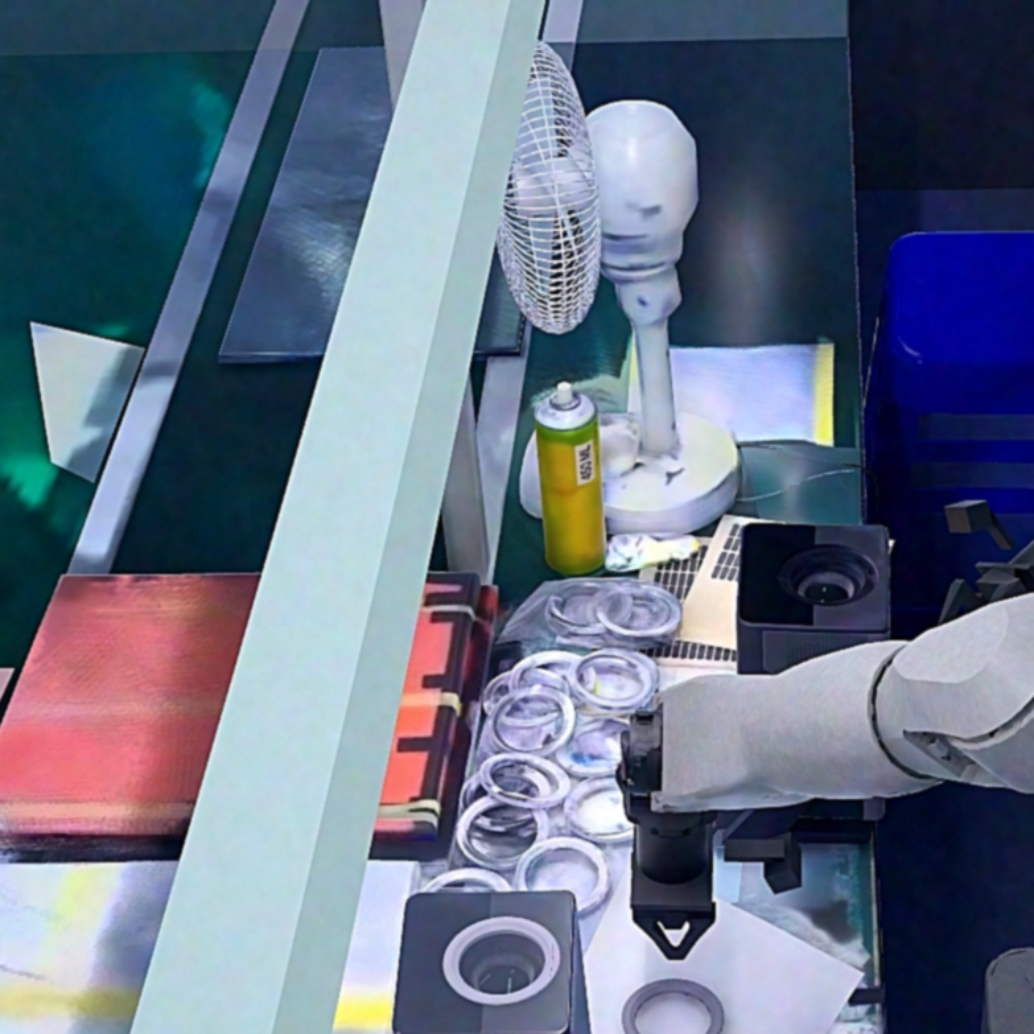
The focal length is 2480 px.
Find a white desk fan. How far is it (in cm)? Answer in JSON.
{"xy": [700, 473], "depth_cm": 260.2}
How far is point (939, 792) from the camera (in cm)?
327.8
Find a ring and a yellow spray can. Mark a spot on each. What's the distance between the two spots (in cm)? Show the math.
Ring: at (540, 753), depth ~ 233.1 cm
Yellow spray can: at (560, 473), depth ~ 247.8 cm
Gap across the image ~ 27.7 cm
Depth gap = 247.8 - 233.1 = 14.7 cm
Total distance = sqrt(gap across the image**2 + depth gap**2) = sqrt(27.7**2 + 14.7**2) = 31.4 cm
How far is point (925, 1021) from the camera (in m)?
2.982
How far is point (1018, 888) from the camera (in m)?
3.136
